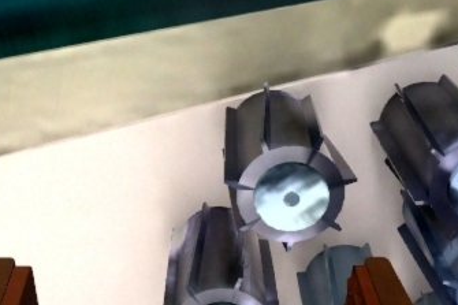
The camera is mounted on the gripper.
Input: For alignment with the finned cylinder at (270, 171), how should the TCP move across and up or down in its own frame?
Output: Move the gripper 3.0 centimetres to the right and 4.1 centimetres down.
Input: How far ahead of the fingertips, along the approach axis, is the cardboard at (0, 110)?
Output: Still 17.4 centimetres.
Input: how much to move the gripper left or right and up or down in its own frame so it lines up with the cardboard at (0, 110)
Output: In gripper coordinates, pointing the fingers straight at the cardboard at (0, 110) calls for a shift of 9.1 centimetres to the left and 6.0 centimetres down.
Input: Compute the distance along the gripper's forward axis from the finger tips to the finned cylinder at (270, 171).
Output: Approx. 9.6 centimetres.
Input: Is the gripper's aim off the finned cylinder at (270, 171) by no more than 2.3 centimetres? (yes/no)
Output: No
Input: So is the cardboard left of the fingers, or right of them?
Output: Left for the cardboard.
